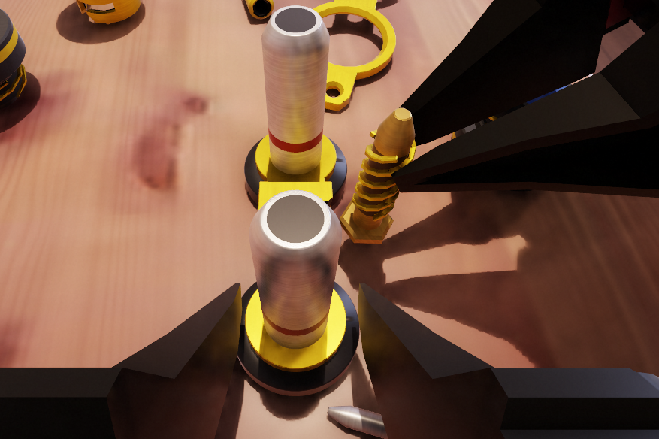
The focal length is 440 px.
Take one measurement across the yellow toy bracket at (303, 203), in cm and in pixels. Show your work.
Real size ≈ 12.4 cm
Endpoints: (296, 396), (311, 9)
Apparent size = √((311 − 296)² + (396 − 9)²) = 387 px
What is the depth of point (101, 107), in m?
0.228
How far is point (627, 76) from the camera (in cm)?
10.1
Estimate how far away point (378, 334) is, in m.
0.116
